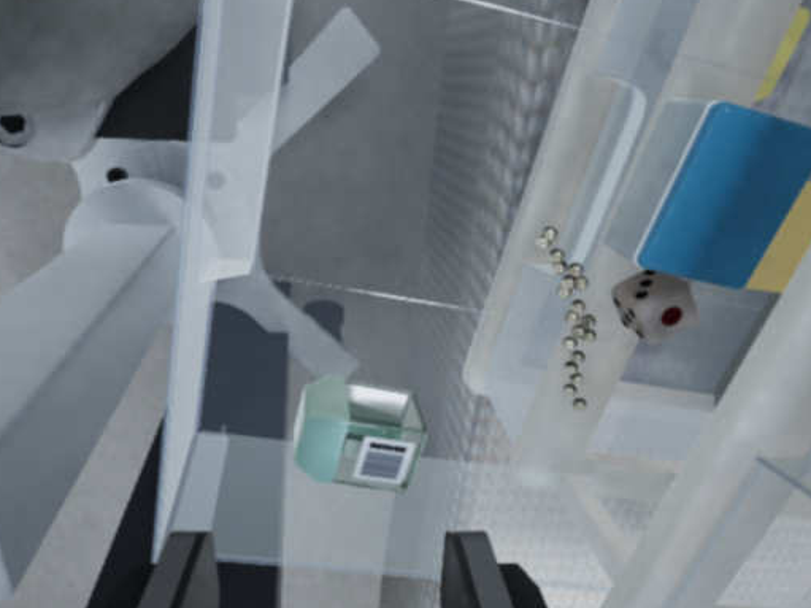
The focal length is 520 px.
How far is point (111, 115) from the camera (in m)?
0.18
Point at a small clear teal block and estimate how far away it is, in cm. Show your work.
Position in the image: (381, 411)
Edges: (375, 488), (388, 387)
Span in the image = √((388 - 375)² + (488 - 387)²) = 102 px
True span ≈ 3.0 cm
Depth = focal length × true span / span in the image = 520 × 3.0 / 102 = 15.3 cm
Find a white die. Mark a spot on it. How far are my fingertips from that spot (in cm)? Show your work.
Where the fingertips would meet: at (328, 586), depth ≈ 9.5 cm
White die: at (662, 310), depth ≈ 14.3 cm
Forward = object depth - fingertip depth = 14.3 - 9.5 = 4.8 cm
Right of the fingertips ≈ 9.1 cm
Down from the fingertips ≈ -5.1 cm
Distance = √(forward² + right² + down²) = √(4.8² + 9.1² + (-5.1)²) = 11.5 cm
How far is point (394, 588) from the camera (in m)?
0.45
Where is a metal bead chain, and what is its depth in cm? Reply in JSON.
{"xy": [578, 329], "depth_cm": 15.8}
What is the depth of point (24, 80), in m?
0.12
